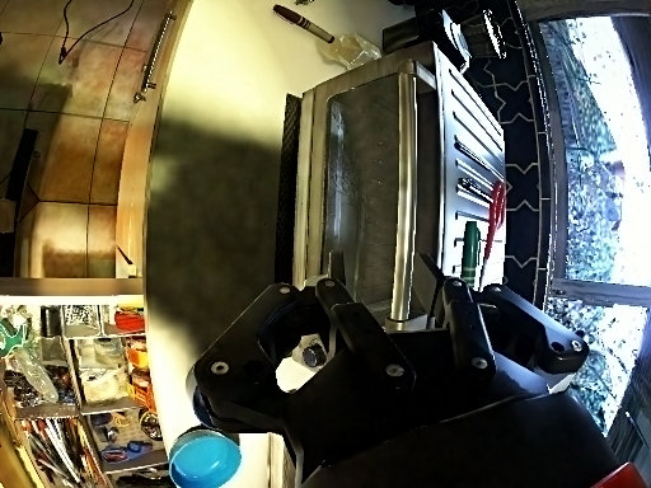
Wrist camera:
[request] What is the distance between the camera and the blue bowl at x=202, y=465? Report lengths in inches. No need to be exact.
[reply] Depth: 14 in.
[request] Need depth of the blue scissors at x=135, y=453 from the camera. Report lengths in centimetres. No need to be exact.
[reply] Its depth is about 41 cm.
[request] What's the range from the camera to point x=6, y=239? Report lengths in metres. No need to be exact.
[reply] It's roughly 0.58 m from the lens.
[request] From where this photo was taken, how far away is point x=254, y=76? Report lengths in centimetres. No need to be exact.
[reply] The camera is 39 cm from point x=254, y=76.
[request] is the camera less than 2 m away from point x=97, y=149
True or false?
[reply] true
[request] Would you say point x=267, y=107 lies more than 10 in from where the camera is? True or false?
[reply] true
